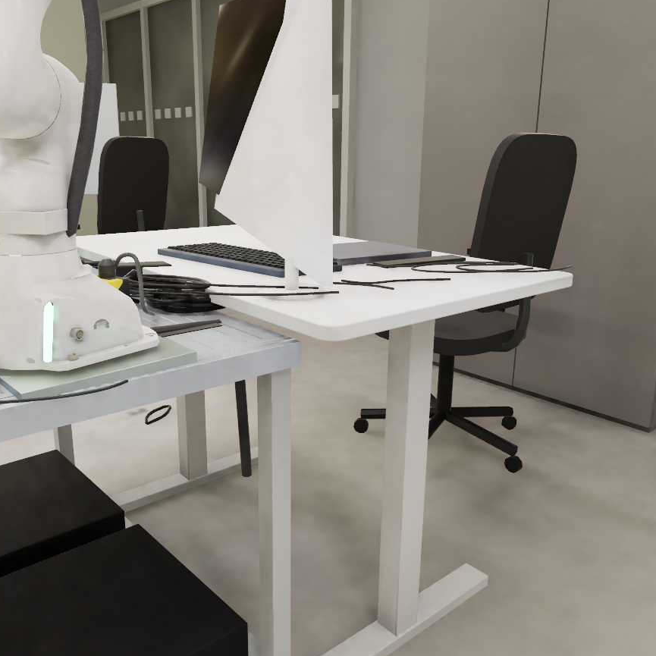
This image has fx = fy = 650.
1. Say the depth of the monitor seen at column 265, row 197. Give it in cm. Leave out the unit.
109
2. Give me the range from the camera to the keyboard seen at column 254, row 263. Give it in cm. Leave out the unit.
135
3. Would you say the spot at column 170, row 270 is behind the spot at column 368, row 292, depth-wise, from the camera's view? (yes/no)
yes
